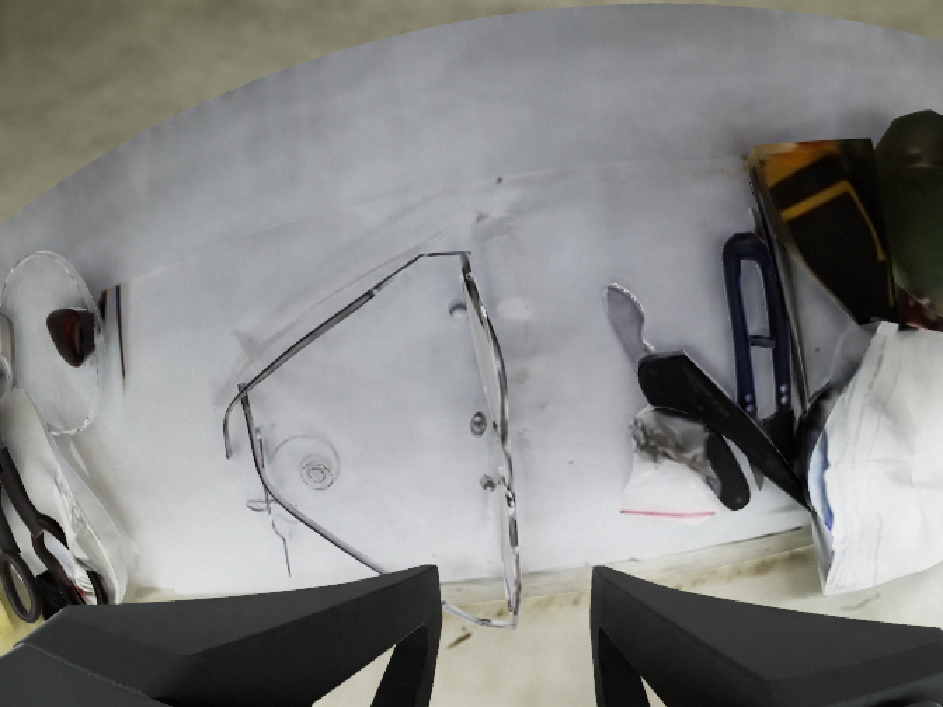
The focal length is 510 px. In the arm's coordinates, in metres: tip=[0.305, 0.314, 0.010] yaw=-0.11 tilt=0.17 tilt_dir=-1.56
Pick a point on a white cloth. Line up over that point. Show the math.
White cloth: at (887, 378)
Going straight down, the gripper lands at: (520, 431)
Error right in the image ≈ 0.123 m
Error up in the image ≈ 0.032 m
Image right, in the arm's axes = (cos(yaw), sin(yaw)) = (cos(-0.11), sin(-0.11)) = (0.994, -0.110)
Image up, in the arm's axes = (-sin(yaw), cos(yaw)) = (0.110, 0.994)
Move = error right * image right + error up * image up = 0.123 * (0.994, -0.110) + 0.032 * (0.110, 0.994) = (0.126, 0.018) m
Goal = tip + move = (0.305, 0.314) + (0.126, 0.018) = (0.431, 0.332) m
Distance to move = sqrt(0.126^2 + 0.018^2) = 0.127 m
Lined up before the move (within 0.02 m)? 0.127 >= 0.02, so no
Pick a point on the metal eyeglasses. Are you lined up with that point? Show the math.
Metal eyeglasses: at (491, 358)
Going straight down, the gripper lands at: (520, 431)
Error right in the image ≈ -0.007 m
Error up in the image ≈ 0.037 m
Image right, in the arm's axes = (cos(yaw), sin(yaw)) = (cos(-0.11), sin(-0.11)) = (0.994, -0.110)
Image up, in the arm's axes = (-sin(yaw), cos(yaw)) = (0.110, 0.994)
Move = error right * image right + error up * image up = -0.007 * (0.994, -0.110) + 0.037 * (0.110, 0.994) = (-0.003, 0.038) m
Goal = tip + move = (0.305, 0.314) + (-0.003, 0.038) = (0.302, 0.352) m
Distance to move = sqrt((-0.003)^2 + 0.038^2) = 0.038 m
Lined up (within 0.02 m)? 0.038 >= 0.02, so no
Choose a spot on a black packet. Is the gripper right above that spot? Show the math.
Black packet: at (813, 205)
Going straight down, the gripper lands at: (520, 431)
Error right in the image ≈ 0.087 m
Error up in the image ≈ 0.084 m
Image right, in the arm's axes = (cos(yaw), sin(yaw)) = (cos(-0.11), sin(-0.11)) = (0.994, -0.110)
Image up, in the arm's axes = (-sin(yaw), cos(yaw)) = (0.110, 0.994)
Move = error right * image right + error up * image up = 0.087 * (0.994, -0.110) + 0.084 * (0.110, 0.994) = (0.096, 0.074) m
Goal = tip + move = (0.305, 0.314) + (0.096, 0.074) = (0.401, 0.388) m
Distance to move = sqrt(0.096^2 + 0.074^2) = 0.121 m
Lined up (within 0.02 m)? 0.121 >= 0.02, so no
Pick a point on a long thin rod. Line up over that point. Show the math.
Long thin rod: at (776, 265)
Going straight down, the gripper lands at: (520, 431)
Error right in the image ≈ 0.087 m
Error up in the image ≈ 0.064 m
Image right, in the arm's axes = (cos(yaw), sin(yaw)) = (cos(-0.11), sin(-0.11)) = (0.994, -0.110)
Image up, in the arm's axes = (-sin(yaw), cos(yaw)) = (0.110, 0.994)
Move = error right * image right + error up * image up = 0.087 * (0.994, -0.110) + 0.064 * (0.110, 0.994) = (0.094, 0.054) m
Goal = tip + move = (0.305, 0.314) + (0.094, 0.054) = (0.399, 0.368) m
Distance to move = sqrt(0.094^2 + 0.054^2) = 0.108 m
Lined up before the move (within 0.02 m)? 0.108 >= 0.02, so no
